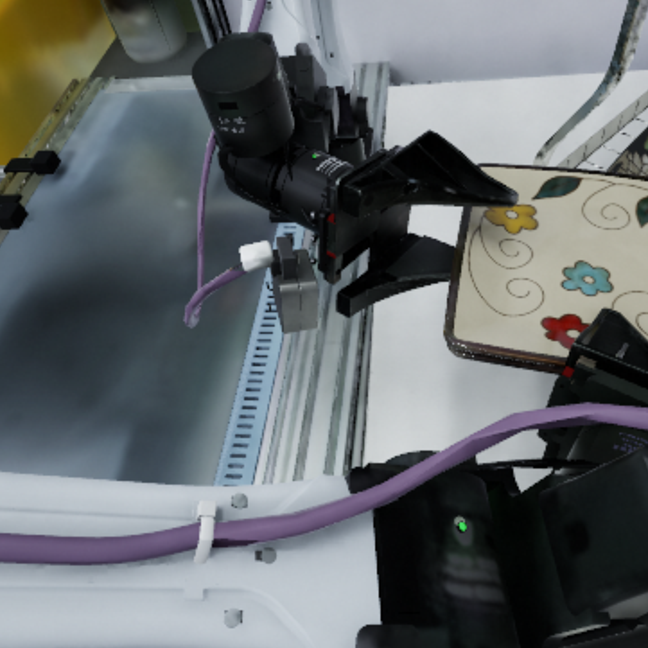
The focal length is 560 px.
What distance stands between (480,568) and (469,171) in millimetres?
280

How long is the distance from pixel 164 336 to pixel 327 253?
0.36 m

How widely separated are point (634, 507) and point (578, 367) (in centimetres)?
12.9

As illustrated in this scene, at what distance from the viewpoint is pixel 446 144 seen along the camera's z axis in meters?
0.39

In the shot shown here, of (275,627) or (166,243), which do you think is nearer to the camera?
(275,627)

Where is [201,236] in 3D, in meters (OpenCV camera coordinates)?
(-0.098, -0.072, 0.463)

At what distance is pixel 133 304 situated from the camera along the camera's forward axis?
0.72m

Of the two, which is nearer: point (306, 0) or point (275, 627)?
point (275, 627)

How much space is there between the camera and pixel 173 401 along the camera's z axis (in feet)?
2.06

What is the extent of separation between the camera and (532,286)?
38.0cm

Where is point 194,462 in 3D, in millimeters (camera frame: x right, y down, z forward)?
(-130, 142, 579)

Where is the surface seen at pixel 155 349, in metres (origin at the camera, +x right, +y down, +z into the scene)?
(-0.198, 0.030, 0.676)

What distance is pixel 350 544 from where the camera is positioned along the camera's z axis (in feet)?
0.60

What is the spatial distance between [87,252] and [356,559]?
72.4cm

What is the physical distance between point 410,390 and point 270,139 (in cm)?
31.0

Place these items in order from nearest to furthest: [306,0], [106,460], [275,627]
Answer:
[275,627]
[306,0]
[106,460]

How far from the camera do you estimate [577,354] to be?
0.30 metres

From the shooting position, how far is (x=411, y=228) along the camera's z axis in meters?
0.73

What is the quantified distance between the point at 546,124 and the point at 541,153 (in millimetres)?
300

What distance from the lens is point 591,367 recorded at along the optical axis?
0.28m

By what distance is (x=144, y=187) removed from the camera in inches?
34.09

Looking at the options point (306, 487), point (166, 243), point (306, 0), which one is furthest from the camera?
point (166, 243)
